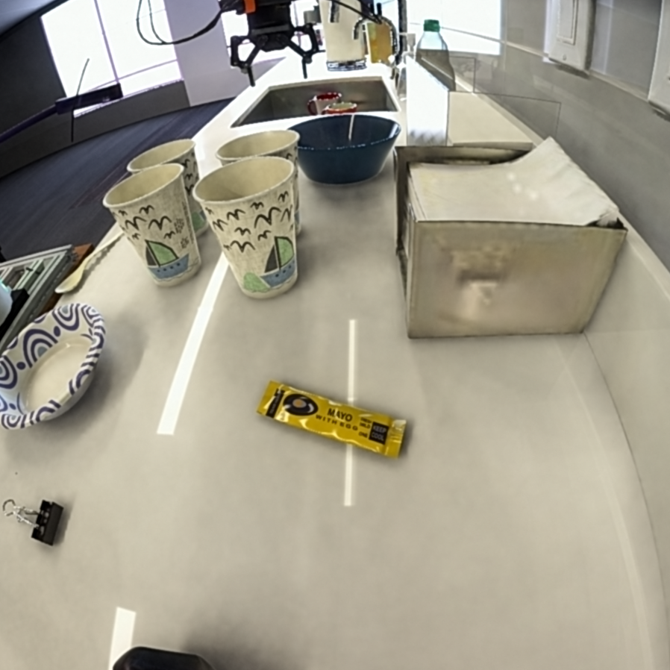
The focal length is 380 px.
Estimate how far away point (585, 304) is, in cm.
26.4
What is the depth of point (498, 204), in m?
0.270
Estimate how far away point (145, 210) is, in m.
0.313
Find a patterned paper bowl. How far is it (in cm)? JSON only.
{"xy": [22, 374], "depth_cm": 32.0}
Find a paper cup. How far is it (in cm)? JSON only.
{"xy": [253, 207], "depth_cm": 27.5}
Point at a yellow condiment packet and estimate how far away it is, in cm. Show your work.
Pixel: (289, 404)
Endpoints: (262, 399), (402, 439)
Apparent span = √((402 − 262)² + (439 − 399)²) = 146 px
Physical span ≈ 10.4 cm
Distance = focal length × physical span / apparent span = 380 × 10.4 / 146 = 27.1 cm
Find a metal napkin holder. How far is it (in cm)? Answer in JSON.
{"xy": [563, 267], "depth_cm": 24.0}
